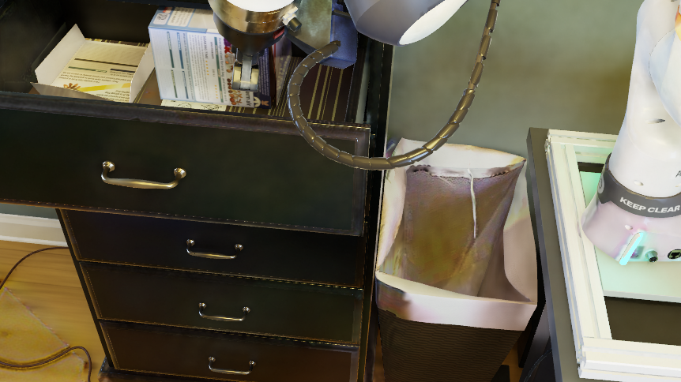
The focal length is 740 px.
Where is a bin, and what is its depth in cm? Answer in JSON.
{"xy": [484, 267], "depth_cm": 207.5}
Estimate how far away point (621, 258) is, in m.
1.086
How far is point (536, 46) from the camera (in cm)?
165.6
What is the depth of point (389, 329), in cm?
170.2
